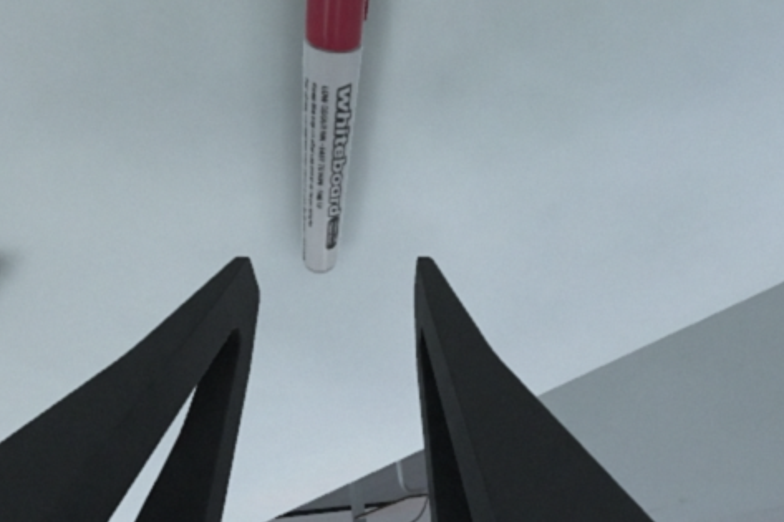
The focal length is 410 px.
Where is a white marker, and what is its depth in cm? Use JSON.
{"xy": [320, 138], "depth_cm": 12.8}
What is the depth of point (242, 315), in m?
0.086
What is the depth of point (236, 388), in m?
0.083
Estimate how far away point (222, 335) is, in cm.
7.5
